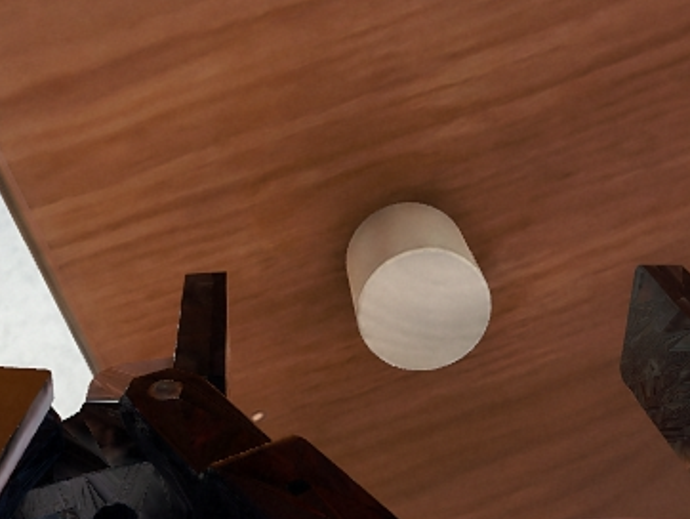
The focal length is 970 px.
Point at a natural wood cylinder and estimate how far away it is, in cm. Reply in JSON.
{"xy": [446, 302], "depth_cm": 20.4}
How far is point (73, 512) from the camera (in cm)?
11.7
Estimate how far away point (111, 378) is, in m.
0.133
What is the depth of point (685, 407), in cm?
14.3
